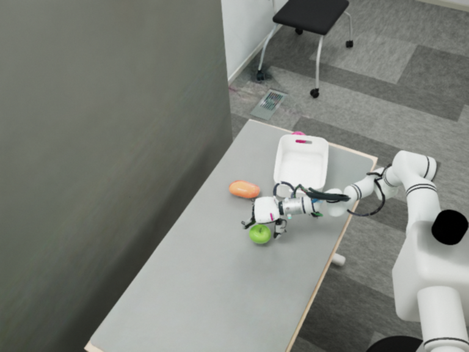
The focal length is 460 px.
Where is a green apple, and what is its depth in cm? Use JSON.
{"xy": [262, 236], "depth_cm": 165.4}
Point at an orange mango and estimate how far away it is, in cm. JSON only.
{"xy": [252, 192], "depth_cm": 181.1}
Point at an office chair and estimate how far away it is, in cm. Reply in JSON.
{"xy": [306, 25], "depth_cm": 318.0}
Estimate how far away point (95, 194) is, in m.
1.597
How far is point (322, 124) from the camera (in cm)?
321.5
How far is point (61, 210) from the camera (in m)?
1.464
